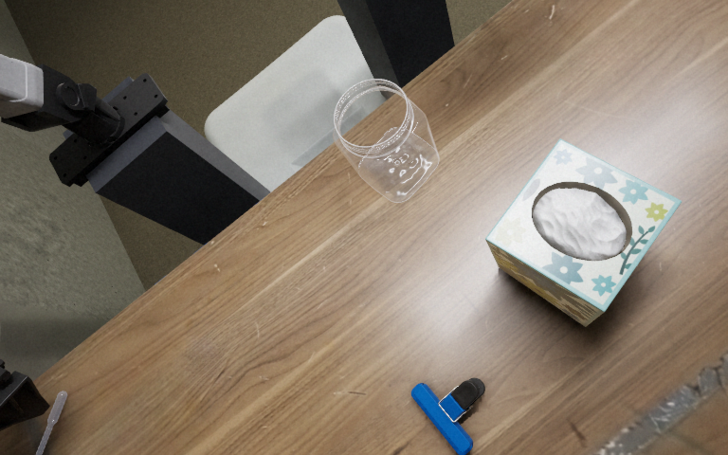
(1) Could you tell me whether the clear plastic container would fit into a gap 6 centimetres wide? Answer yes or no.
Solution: no
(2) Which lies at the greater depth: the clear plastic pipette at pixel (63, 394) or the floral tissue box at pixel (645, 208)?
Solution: When the clear plastic pipette at pixel (63, 394) and the floral tissue box at pixel (645, 208) are compared by camera distance, the farther is the clear plastic pipette.
